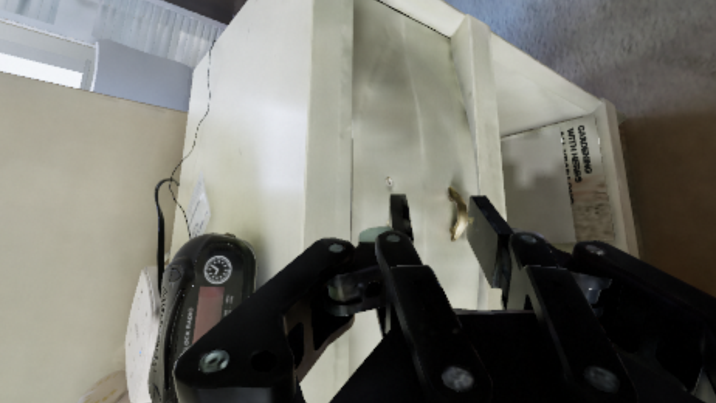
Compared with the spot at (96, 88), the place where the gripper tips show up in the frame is lower.
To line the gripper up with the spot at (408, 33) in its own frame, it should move 0.6 cm right and 8.3 cm up.
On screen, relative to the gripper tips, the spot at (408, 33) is higher.
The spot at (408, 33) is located 26.5 cm from the end effector's fingertips.
